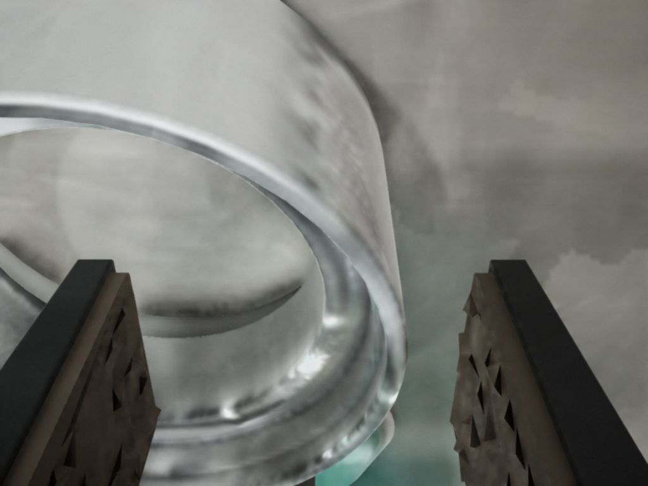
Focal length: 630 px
Q: Is the gap between the fingertips and the spot at pixel [69, 3] smaller than 2cm?
A: nope
Q: how far forward along the gripper's axis is the spot at pixel [238, 315] relative to the finger tips
(Unit: cm) No need to be exact. Digits only.
A: 4
Q: Horizontally speaking, is the spot at pixel [238, 315] right of the tool tip?
A: nope
Q: What's the forward offset of the spot at pixel [321, 49] from the fingertips along the tool axis? (Unit: cm) No need to be exact. Digits only.
A: 2
